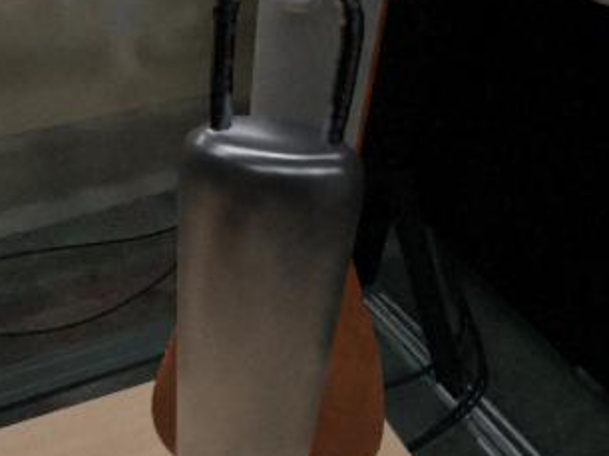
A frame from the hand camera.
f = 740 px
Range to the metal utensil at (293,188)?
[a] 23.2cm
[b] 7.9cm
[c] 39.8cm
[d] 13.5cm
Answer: [b]
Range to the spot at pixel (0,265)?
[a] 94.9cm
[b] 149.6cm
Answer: [b]
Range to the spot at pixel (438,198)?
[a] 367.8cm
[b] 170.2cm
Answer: [b]
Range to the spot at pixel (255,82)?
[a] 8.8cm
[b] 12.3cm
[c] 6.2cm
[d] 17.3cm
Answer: [b]
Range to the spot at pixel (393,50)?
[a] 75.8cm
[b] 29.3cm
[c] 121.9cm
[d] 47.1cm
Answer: [c]
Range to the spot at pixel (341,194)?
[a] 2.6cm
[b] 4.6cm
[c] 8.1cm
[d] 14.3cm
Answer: [c]
